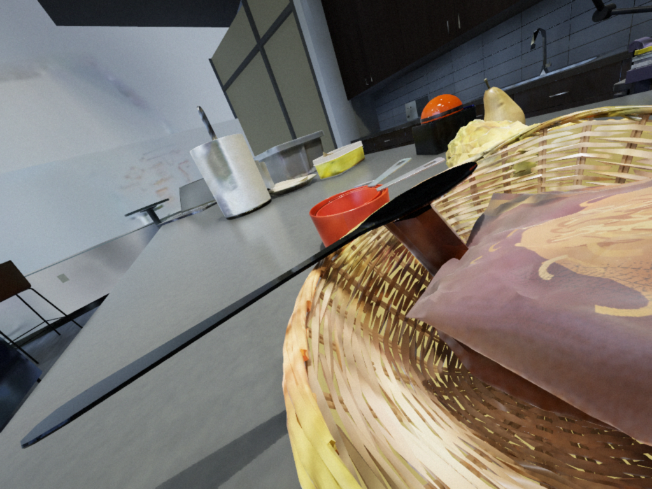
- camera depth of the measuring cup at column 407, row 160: 298 millimeters
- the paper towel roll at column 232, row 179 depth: 653 millimeters
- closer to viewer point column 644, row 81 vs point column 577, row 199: point column 577, row 199
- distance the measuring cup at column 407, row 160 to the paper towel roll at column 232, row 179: 517 millimeters
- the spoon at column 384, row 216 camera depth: 118 millimeters
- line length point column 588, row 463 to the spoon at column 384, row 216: 103 millimeters
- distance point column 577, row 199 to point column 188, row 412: 214 millimeters
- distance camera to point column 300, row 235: 359 millimeters
